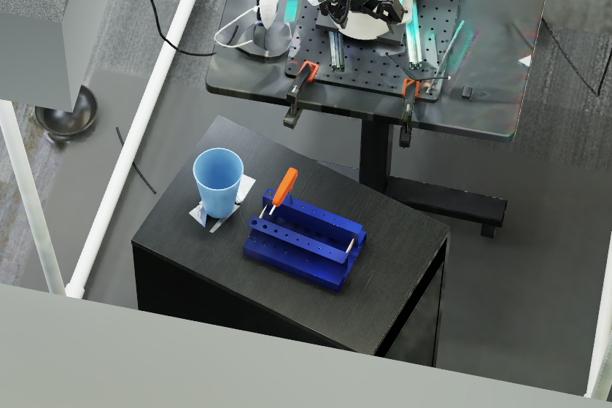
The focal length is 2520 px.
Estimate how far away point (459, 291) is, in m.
5.63
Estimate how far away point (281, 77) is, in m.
4.91
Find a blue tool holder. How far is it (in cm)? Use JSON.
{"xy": [326, 253], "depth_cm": 448.8}
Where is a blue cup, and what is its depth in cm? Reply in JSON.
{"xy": [219, 168], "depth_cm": 459.4}
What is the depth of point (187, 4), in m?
6.00
